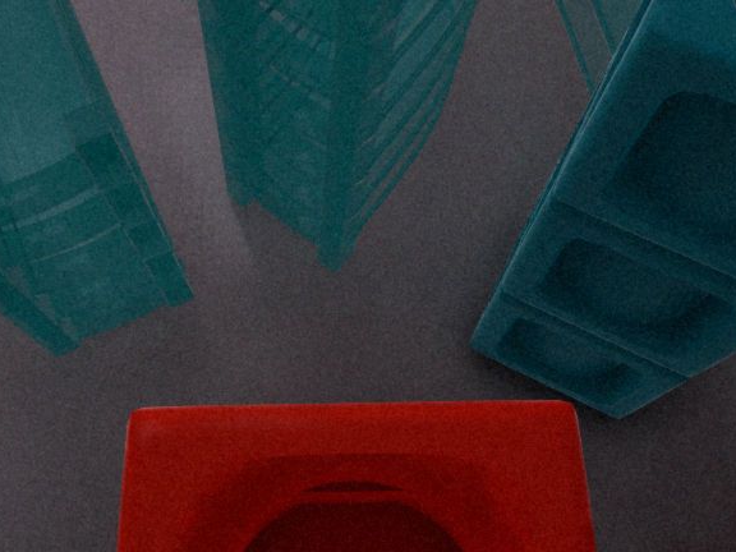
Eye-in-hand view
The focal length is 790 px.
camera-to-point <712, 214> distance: 5 inches
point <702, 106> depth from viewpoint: 4 inches
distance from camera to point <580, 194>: 5 inches
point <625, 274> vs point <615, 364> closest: Point <625, 274>
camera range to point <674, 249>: 5 inches
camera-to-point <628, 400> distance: 8 inches
